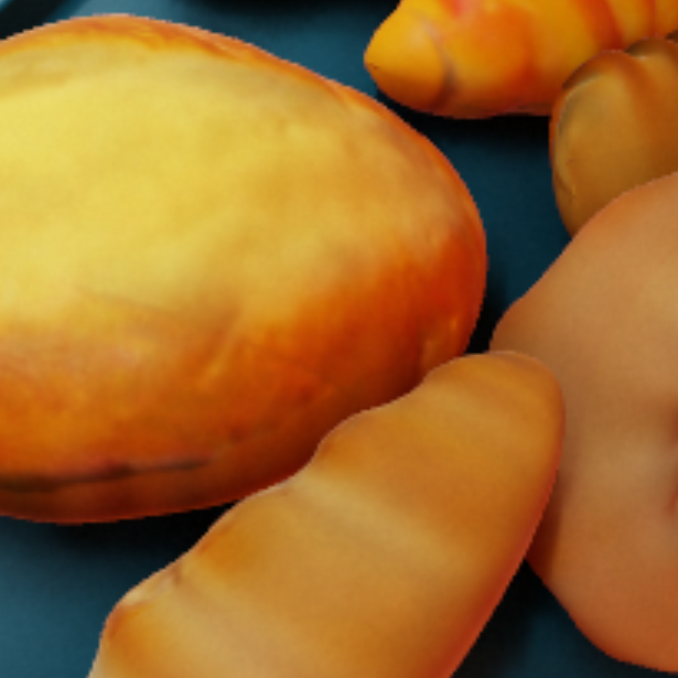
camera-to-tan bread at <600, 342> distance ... 0.143 m
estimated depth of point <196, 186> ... 0.119 m
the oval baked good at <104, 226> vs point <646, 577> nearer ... the oval baked good at <104, 226>
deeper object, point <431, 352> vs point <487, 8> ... point <487, 8>
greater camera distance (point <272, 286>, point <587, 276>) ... point <587, 276>
